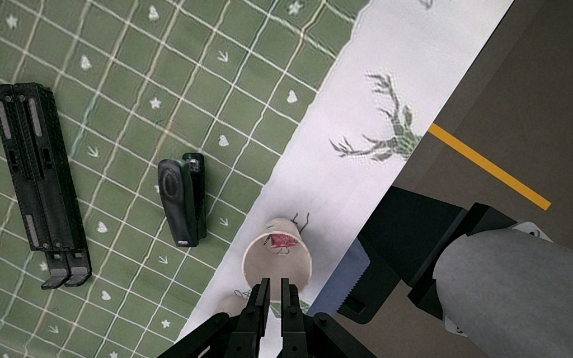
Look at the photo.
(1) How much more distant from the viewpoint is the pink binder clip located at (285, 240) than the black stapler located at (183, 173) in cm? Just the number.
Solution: 4.4
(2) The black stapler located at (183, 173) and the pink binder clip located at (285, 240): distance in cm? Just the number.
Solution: 15.0
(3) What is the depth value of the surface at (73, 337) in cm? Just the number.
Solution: 29.0
